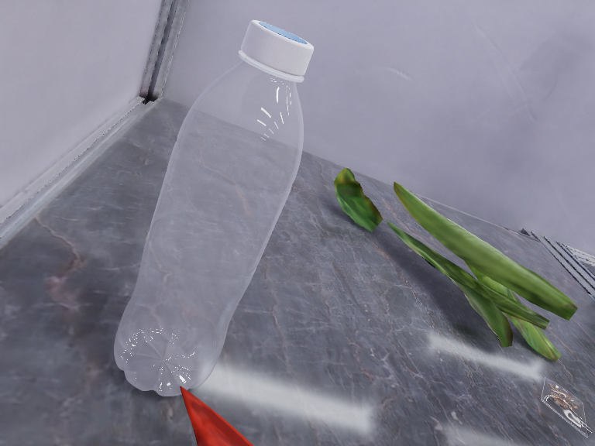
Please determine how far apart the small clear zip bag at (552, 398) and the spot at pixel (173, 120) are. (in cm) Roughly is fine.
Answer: 56
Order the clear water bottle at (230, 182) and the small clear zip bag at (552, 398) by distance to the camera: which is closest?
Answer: clear water bottle
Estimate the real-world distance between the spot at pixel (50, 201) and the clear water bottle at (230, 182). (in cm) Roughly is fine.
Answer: 26
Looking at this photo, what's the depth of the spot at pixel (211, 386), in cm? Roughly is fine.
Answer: 30
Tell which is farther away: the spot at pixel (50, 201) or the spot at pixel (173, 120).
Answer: spot at pixel (173, 120)
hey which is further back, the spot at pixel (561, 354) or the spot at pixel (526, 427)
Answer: spot at pixel (561, 354)
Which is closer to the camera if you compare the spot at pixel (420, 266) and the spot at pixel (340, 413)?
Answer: spot at pixel (340, 413)
